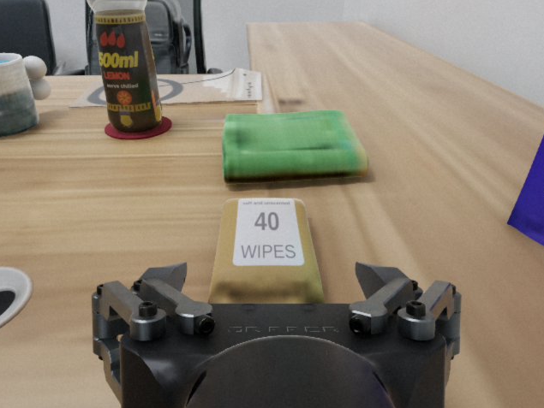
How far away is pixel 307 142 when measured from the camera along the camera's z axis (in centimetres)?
43.5

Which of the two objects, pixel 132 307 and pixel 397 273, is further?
pixel 397 273

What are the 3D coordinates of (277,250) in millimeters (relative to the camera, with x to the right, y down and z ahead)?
(3, 31, 274)

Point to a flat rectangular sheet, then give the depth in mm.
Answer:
(233, 79), 742 mm

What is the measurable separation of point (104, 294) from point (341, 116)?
41.7 cm

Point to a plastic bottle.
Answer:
[125, 23]

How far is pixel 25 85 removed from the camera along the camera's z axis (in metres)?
0.51

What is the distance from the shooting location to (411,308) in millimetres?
116

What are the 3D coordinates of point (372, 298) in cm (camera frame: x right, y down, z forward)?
(3.1, 3.0, 12.9)

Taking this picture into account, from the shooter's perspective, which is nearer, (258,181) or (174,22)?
(258,181)

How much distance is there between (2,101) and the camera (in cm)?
48.8

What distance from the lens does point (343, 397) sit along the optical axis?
2.75 inches

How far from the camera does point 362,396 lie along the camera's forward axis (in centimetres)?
7.3

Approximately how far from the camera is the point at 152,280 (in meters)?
0.14

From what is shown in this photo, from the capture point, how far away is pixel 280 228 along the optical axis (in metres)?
0.29

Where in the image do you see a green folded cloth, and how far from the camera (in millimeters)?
(273, 152), 412 millimeters

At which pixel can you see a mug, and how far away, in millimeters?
(8,88), 488 millimeters

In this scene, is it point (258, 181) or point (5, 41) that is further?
point (5, 41)

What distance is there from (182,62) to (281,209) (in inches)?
48.52

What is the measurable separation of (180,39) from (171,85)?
743 mm
